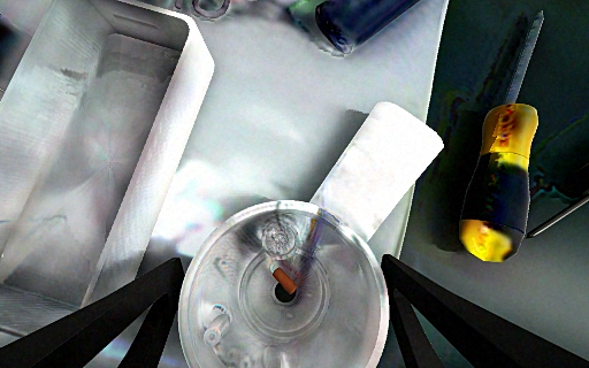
Query: Between the white round plastic housing seen at x=243, y=292 and pixel x=153, y=155, what's the distance? (in millimeters)
Result: 71
Query: Range to pixel x=241, y=285? (in millimeters)
Result: 105
Query: Need depth of the white round plastic housing seen at x=243, y=292 from the camera. (in millimeters)
Result: 104
Query: If I'm looking through this camera, how far away is pixel x=153, y=155? (in millimeters)
Result: 100
Query: Which has the lower depth value, pixel x=267, y=239 or pixel x=266, y=83?
Result: pixel x=267, y=239
Query: How far is pixel x=93, y=135 from pixel x=331, y=113? (in millimeters)
Result: 126
Query: how far pixel x=297, y=130 from pixel x=267, y=239
(in millimeters)
Result: 60
